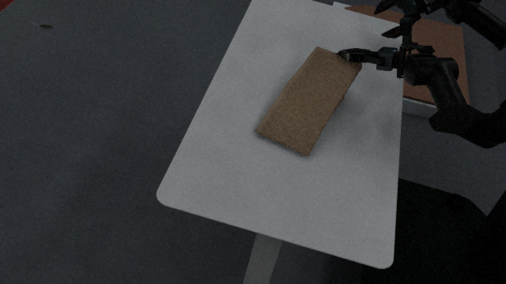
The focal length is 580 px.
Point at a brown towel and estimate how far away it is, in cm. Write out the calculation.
Position in the image: (312, 100)
Edges: (286, 83), (333, 113)
Apparent size = √((333 - 286)² + (113 - 83)²) = 56 px
True size ≈ 16.9 cm
Distance = focal length · true size / apparent size = 580 · 16.9 / 56 = 175.0 cm
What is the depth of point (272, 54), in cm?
193.8
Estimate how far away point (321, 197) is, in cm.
149.2
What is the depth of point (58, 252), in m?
2.161
